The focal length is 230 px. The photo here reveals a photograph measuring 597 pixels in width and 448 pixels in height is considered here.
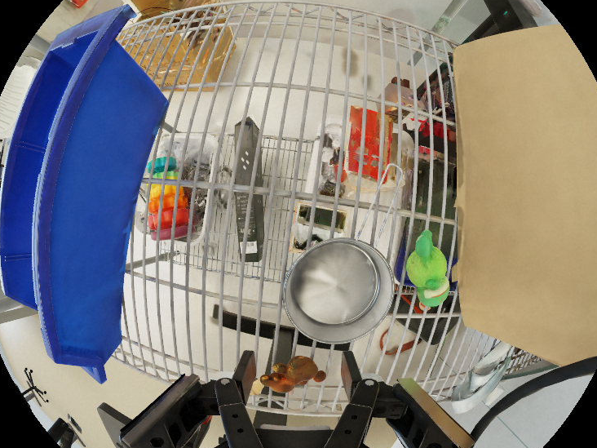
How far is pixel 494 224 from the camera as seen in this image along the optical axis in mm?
172

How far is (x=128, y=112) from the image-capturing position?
0.468ft

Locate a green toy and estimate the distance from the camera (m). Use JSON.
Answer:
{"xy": [428, 266], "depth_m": 0.177}

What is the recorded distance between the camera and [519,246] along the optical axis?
0.15m

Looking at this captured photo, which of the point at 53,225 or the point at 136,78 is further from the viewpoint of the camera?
the point at 136,78

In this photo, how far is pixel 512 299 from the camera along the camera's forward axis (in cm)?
14.7

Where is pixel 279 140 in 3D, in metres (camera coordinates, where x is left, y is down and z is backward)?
(0.018, -0.079, -0.204)

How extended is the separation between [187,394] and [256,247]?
603mm

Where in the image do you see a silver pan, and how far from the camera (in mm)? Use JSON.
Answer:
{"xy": [338, 283], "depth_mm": 207}

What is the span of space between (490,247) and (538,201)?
7.3 cm

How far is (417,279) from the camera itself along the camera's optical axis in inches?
7.22

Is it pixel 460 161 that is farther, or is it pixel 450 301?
pixel 450 301

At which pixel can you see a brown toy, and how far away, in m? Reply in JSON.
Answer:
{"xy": [299, 367], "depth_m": 0.187}

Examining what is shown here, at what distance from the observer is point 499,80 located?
0.473 feet

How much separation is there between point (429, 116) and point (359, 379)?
25.8 cm

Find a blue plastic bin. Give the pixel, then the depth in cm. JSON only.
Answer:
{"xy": [88, 104], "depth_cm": 9.5}

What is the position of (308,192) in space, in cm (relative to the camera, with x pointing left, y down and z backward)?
(-2.8, -8.8, -62.4)

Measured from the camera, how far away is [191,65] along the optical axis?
67.8 cm

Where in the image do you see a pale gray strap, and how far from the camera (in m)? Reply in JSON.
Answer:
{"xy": [486, 392], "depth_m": 0.187}

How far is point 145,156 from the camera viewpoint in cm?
19.5

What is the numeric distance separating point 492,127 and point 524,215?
0.10 m

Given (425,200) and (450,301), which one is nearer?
(425,200)
